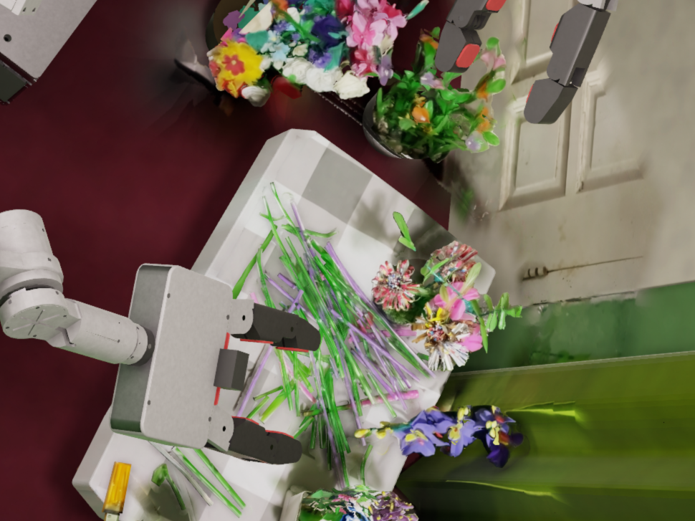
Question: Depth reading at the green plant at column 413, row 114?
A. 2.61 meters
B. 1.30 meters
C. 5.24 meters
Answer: A. 2.61 meters

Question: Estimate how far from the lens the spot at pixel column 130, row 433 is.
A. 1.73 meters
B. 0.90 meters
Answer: A. 1.73 meters

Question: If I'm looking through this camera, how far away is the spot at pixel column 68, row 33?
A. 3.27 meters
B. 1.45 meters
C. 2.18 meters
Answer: C. 2.18 meters

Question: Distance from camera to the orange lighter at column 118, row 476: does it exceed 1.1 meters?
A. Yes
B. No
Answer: A. Yes

